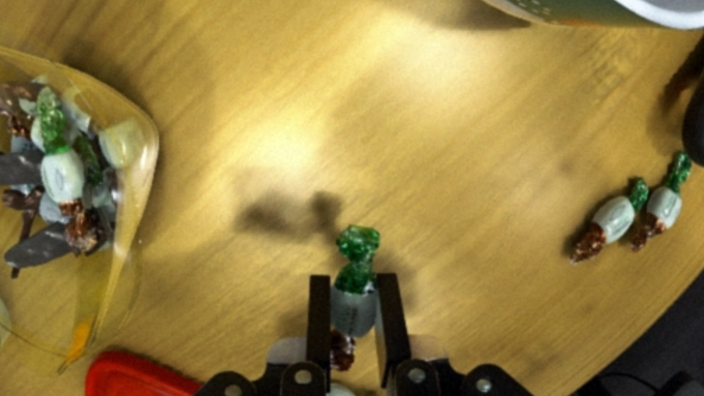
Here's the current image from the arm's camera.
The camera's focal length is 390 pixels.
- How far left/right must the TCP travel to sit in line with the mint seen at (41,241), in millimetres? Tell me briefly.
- Just about 141 mm left.
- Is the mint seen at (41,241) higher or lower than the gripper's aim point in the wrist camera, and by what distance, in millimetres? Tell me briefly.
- The mint seen at (41,241) is 8 mm up.
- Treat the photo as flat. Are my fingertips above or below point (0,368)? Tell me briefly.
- In the photo, the fingertips are above point (0,368).
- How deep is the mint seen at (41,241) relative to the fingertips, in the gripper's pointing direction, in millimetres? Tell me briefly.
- 8 mm ahead.
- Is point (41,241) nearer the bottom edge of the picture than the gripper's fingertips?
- No.
